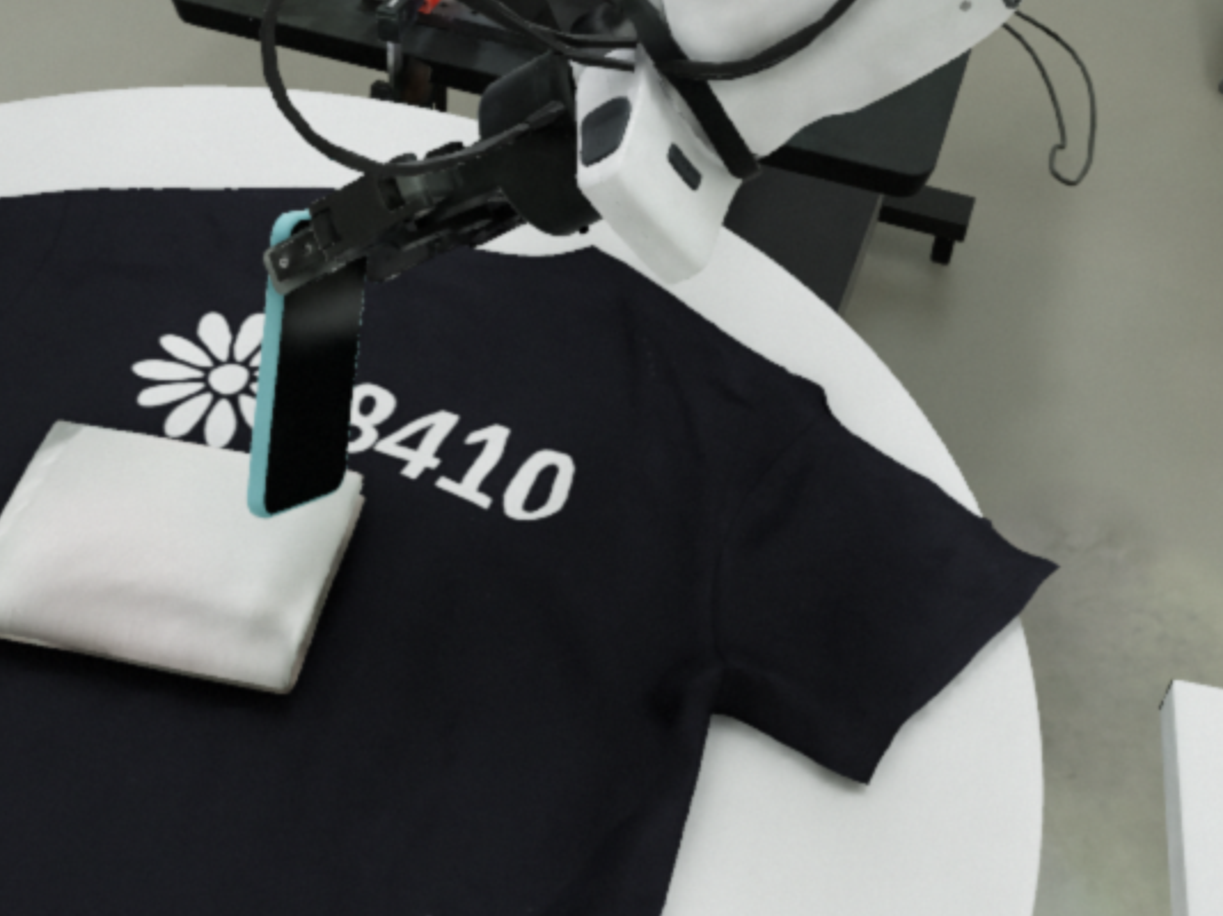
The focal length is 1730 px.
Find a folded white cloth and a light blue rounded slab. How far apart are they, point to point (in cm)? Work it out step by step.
Folded white cloth: pixel (79, 532), depth ~ 86.0 cm
Light blue rounded slab: pixel (301, 454), depth ~ 80.9 cm
Offset in the image plane ~ 12.6 cm
Depth offset = 86.0 - 80.9 = 5.1 cm
Straight-line distance = sqrt(offset in the image plane**2 + depth offset**2) = sqrt(12.6**2 + 5.1**2) = 13.6 cm
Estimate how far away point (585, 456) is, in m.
0.957
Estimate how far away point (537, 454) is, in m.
0.957
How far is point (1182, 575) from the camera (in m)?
1.882
